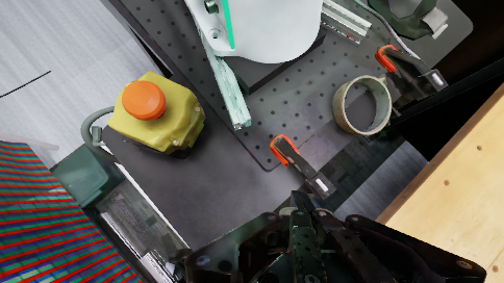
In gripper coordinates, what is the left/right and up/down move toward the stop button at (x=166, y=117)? Move 14 centimetres to the left and 7 centimetres up.
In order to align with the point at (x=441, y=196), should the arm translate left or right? That's right.
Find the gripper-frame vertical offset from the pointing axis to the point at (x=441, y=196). For the arm to point straight at the point at (x=441, y=196), its up/down shift in the tool frame is 4 centimetres down.
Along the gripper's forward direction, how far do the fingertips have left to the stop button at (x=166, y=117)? 8 centimetres from the fingertips.
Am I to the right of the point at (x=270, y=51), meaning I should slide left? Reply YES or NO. YES
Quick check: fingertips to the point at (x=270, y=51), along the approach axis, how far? 12 centimetres along the approach axis.
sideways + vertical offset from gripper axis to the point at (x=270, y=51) In the end effector's frame, pointing the fingers straight at the point at (x=270, y=51) calls for a shift of 2 centimetres to the left and 15 centimetres up.
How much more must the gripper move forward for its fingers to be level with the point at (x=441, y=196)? Still 11 centimetres.
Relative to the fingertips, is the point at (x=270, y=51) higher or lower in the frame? The point at (x=270, y=51) is higher in the frame.
